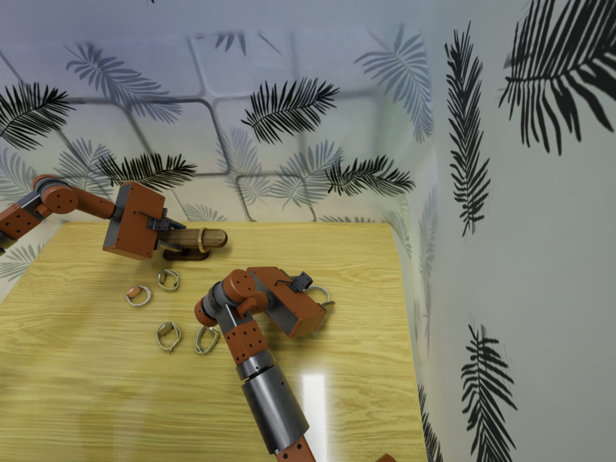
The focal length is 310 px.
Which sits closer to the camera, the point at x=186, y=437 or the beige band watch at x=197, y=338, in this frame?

Looks like the point at x=186, y=437.

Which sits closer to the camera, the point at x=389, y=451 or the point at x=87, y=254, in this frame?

Looks like the point at x=389, y=451.

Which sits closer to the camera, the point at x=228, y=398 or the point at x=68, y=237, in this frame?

Looks like the point at x=228, y=398.

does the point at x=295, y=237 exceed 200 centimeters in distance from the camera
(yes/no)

no

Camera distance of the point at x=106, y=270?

About 82.2 centimeters from the camera.

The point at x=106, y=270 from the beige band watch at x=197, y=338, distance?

roughly 36.3 centimeters

